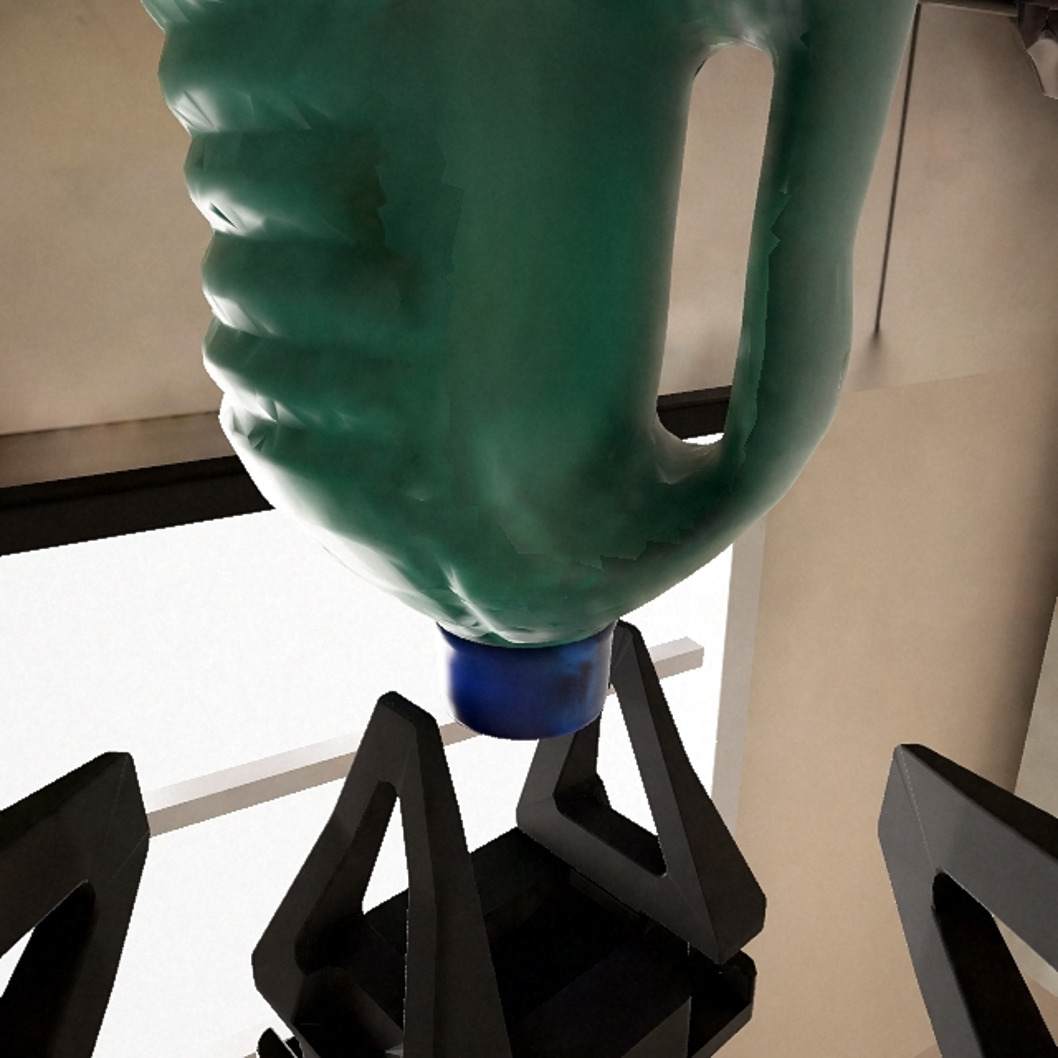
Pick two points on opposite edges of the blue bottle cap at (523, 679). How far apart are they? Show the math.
Real size ~ 3.1 cm
Endpoints: (438, 679), (608, 680)
Size in the image = sqrt((608 - 438)**2 + (680 - 679)**2) = 170 px
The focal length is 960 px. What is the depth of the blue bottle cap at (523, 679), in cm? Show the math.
Distance = focal length * real size / size in the image = 960 * 3.1 / 170 = 17.5 cm
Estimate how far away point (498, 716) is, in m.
0.169
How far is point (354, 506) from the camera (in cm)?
12.7
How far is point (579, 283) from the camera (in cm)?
12.7
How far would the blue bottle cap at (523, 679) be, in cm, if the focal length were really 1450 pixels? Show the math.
Distance = focal length * real size / size in the image = 1450 * 3.1 / 170 = 26.4 cm
